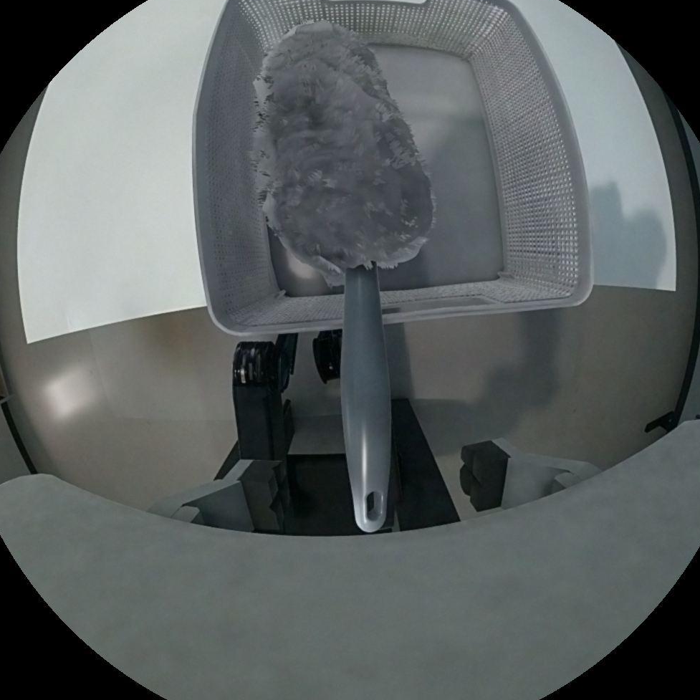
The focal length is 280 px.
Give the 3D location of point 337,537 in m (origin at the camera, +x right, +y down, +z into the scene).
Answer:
(-0.002, 0.029, 0.035)

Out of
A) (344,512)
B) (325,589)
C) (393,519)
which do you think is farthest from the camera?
(344,512)

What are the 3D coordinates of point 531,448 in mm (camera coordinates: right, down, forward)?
(1008, 557, 1245)

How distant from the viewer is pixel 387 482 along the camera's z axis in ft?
0.455

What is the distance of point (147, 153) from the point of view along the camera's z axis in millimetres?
224

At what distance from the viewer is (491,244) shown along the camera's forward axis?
0.259m

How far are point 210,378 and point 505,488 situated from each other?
49.13 inches

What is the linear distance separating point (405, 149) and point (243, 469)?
16.3cm

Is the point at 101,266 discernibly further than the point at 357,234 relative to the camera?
Yes

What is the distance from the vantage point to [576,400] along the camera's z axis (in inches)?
46.06

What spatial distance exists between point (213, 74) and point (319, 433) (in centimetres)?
121.9

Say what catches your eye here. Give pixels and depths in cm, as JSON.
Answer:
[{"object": "grey duster", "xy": [362, 151], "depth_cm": 10.7}]

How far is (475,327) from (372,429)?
106.4cm

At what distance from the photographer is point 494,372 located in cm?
111.4

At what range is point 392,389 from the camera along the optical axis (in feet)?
3.708

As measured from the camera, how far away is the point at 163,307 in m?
0.281

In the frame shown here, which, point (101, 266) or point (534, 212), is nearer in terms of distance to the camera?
point (534, 212)

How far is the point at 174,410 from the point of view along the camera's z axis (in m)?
1.167
